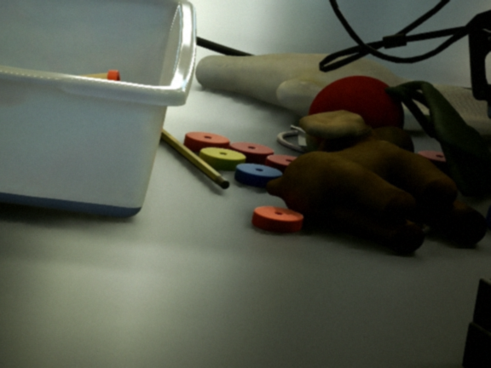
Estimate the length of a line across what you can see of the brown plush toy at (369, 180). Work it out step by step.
Actual size: about 14.1 cm
Opposite edges: (297, 157), (484, 218)
Apparent size = sqrt((484 - 297)^2 + (218 - 157)^2) = 197 px
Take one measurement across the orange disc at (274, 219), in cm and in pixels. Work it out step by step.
Actual size: about 3.5 cm
Opposite edges: (252, 215), (302, 224)
Apparent size = sqrt((302 - 252)^2 + (224 - 215)^2) = 51 px
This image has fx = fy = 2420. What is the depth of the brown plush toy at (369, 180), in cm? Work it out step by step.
Depth = focal length * actual size / apparent size = 2420 * 14.1 / 197 = 173.2 cm
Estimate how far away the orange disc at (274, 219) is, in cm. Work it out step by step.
Depth = focal length * actual size / apparent size = 2420 * 3.5 / 51 = 166.1 cm
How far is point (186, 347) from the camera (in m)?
1.44
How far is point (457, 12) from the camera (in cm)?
266.7
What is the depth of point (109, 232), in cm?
164.9
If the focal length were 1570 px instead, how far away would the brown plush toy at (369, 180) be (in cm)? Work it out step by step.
Depth = focal length * actual size / apparent size = 1570 * 14.1 / 197 = 112.4 cm
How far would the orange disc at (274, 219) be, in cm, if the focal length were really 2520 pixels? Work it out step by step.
Depth = focal length * actual size / apparent size = 2520 * 3.5 / 51 = 172.9 cm
